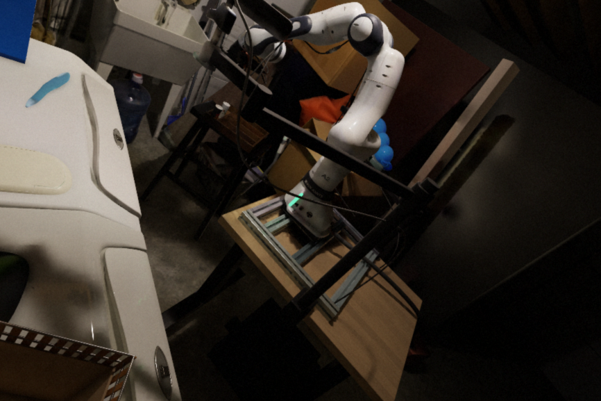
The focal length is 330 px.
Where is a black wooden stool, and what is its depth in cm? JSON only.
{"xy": [201, 123], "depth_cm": 177.9}
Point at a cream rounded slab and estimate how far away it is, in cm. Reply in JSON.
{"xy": [20, 172], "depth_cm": 64.8}
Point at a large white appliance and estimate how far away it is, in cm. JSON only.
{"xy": [114, 171], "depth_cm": 86.2}
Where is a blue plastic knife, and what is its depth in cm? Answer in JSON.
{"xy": [37, 95], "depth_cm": 83.1}
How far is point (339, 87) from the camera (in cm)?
213.2
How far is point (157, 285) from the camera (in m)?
1.67
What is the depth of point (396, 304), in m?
1.27
